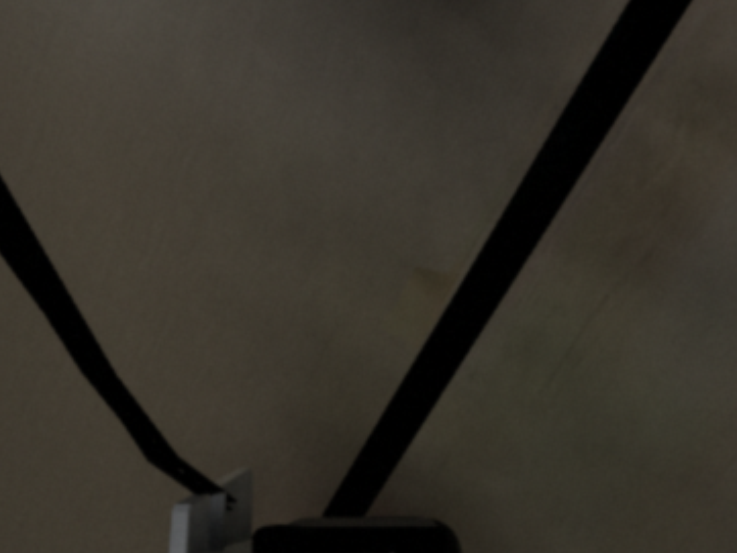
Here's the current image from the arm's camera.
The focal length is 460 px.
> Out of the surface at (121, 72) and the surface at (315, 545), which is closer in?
The surface at (315, 545)
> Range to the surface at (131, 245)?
16.8 centimetres
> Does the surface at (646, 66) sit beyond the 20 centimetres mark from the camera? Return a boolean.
False
